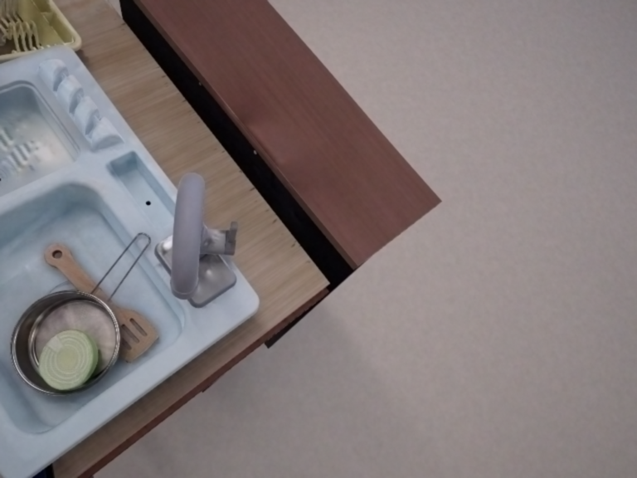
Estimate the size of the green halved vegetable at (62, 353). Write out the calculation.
Real size ≈ 5.4 cm
Endpoints: (49, 340), (87, 379)
Size in pixels = √((87 - 49)² + (379 - 340)²) = 54 px
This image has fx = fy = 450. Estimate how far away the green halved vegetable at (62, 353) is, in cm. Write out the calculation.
Depth = focal length · real size / size in pixels = 450 · 5.4 / 54 = 45.0 cm
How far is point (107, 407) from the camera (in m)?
0.41
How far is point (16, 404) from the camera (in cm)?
41.8
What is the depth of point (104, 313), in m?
0.47
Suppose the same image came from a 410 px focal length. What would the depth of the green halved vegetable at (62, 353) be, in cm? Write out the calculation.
Depth = focal length · real size / size in pixels = 410 · 5.4 / 54 = 41.0 cm
